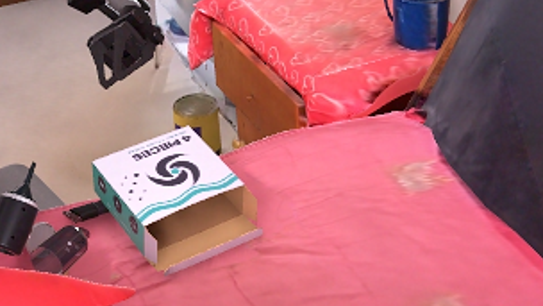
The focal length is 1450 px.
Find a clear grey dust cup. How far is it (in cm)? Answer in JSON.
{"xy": [74, 240], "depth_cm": 197.8}
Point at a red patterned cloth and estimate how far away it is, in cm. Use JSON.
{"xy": [318, 31], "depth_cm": 233.9}
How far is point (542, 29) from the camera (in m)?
2.03
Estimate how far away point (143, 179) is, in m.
2.03
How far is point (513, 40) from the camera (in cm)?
207.3
